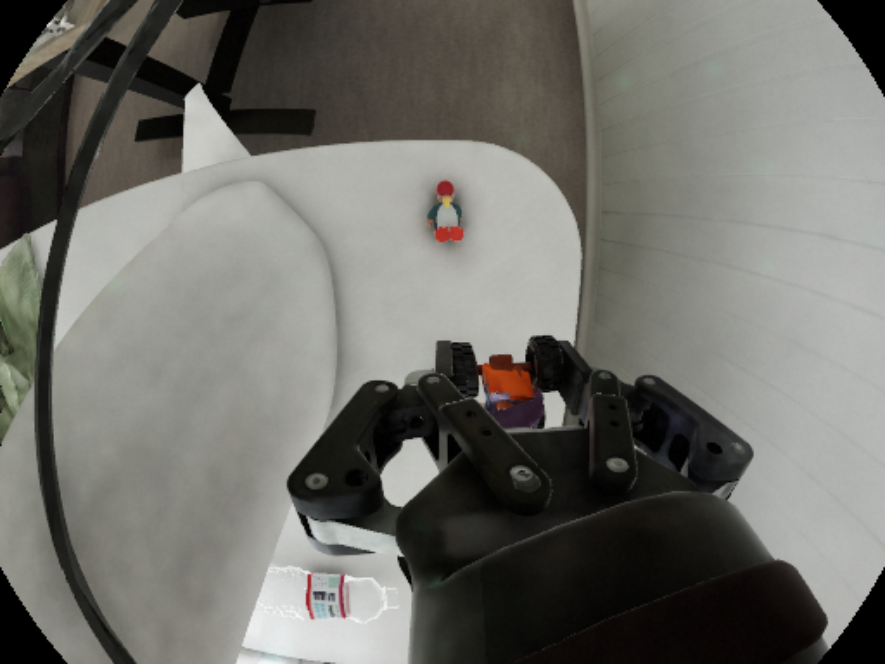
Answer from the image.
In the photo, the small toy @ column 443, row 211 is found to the left of the gripper.
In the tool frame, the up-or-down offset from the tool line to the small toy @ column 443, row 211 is 0.070 m up.
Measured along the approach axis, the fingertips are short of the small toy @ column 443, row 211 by 0.045 m.
